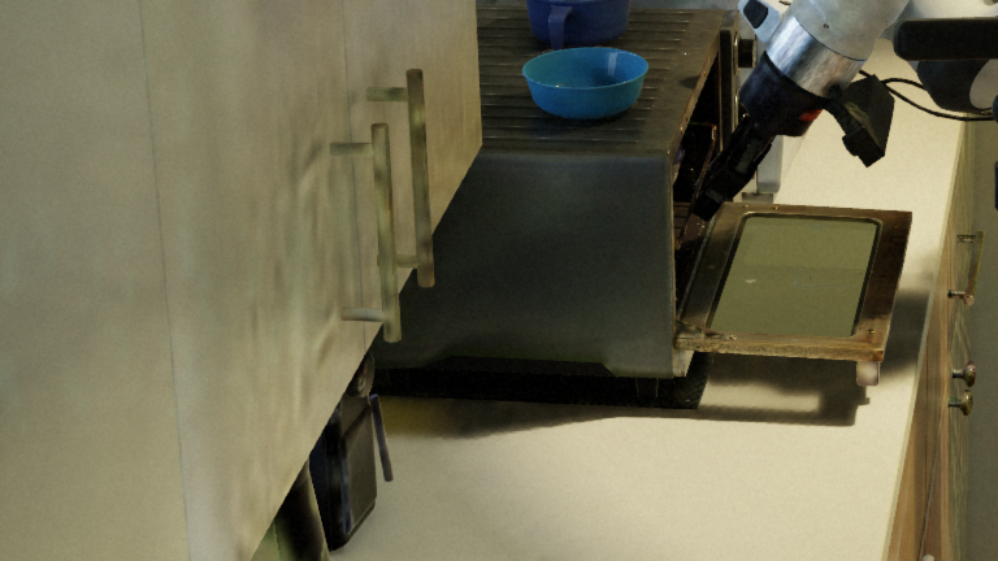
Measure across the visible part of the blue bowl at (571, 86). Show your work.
Physical size ≈ 10.5 cm
Edges: (529, 87), (643, 80)
Apparent size = √((643 - 529)² + (87 - 80)²) = 114 px
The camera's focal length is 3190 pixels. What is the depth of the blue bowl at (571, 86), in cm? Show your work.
Distance = focal length × physical size / apparent size = 3190 × 10.5 / 114 = 293.8 cm
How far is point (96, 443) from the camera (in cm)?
150.8
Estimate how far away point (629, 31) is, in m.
3.179
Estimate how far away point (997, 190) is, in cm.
238.9
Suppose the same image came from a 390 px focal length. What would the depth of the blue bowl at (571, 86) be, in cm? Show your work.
Distance = focal length × physical size / apparent size = 390 × 10.5 / 114 = 35.9 cm
